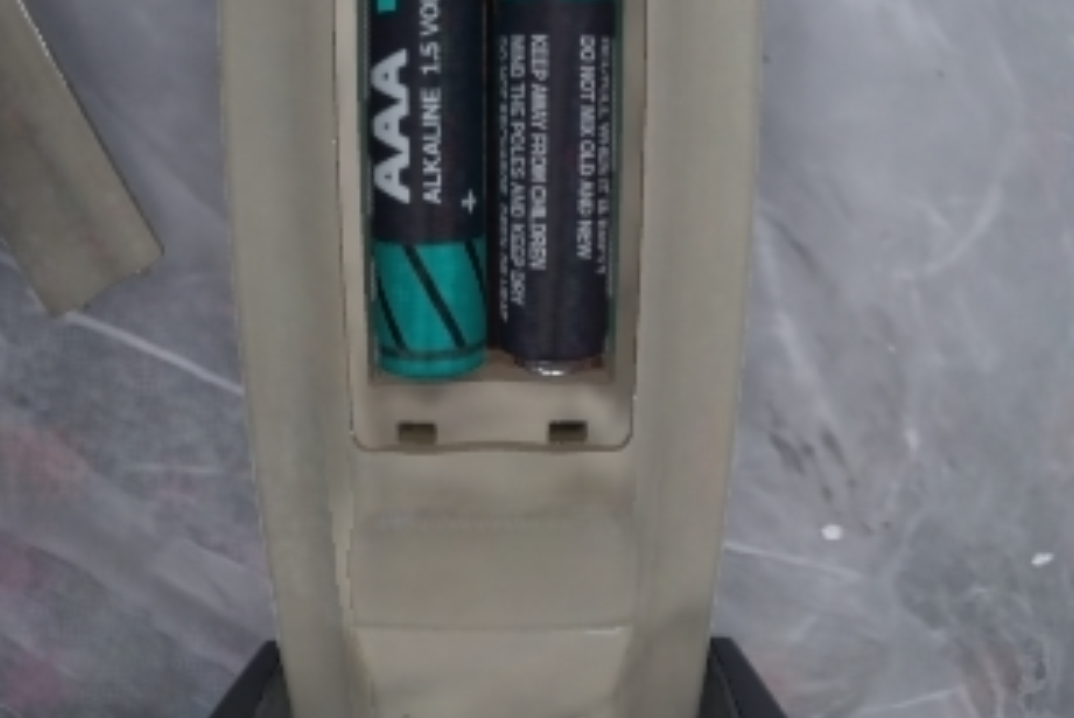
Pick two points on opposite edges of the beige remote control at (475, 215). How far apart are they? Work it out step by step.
True span ≈ 4.8 cm
Opposite edges: (228, 215), (754, 215)
Apparent span = 754 - 228 = 526 px
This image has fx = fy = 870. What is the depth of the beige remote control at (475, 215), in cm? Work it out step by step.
Depth = focal length * true span / apparent span = 870 * 4.8 / 526 = 7.9 cm
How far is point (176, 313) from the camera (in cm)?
12.2
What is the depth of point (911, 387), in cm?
11.5
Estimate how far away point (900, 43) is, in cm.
9.4
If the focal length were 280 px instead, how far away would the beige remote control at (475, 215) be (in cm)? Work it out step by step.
Depth = focal length * true span / apparent span = 280 * 4.8 / 526 = 2.6 cm
